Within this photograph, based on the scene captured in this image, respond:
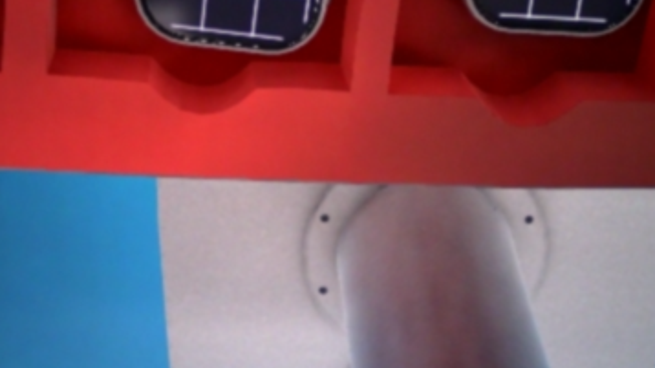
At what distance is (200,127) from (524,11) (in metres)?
0.08

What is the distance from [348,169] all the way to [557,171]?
0.05 metres

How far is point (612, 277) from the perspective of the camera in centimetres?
114.2

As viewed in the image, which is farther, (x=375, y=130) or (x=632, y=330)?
(x=632, y=330)

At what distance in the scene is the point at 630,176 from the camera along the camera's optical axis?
0.824 ft

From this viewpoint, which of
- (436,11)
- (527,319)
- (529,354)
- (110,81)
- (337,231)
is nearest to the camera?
(110,81)

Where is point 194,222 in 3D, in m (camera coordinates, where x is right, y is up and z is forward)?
(-0.137, -0.040, 1.099)

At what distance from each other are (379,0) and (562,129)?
0.05m

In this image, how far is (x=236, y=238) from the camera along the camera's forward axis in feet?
3.64

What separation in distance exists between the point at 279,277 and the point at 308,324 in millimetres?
68

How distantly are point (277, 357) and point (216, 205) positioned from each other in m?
0.20

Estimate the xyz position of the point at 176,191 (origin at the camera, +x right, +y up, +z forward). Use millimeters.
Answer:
(-153, -7, 1083)

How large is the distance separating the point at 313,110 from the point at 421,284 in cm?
69.0

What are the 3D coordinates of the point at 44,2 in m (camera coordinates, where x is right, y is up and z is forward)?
(-0.058, 0.037, 0.217)

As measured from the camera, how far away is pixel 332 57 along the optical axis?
0.25m

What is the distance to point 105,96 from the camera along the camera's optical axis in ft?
0.74

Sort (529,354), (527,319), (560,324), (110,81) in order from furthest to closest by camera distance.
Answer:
(560,324) → (527,319) → (529,354) → (110,81)

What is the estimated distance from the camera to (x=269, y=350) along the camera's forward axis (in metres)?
1.17

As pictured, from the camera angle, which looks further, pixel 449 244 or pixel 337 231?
pixel 337 231

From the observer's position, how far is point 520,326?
882mm

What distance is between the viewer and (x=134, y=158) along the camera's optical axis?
0.768 ft

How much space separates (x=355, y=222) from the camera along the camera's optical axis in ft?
3.50
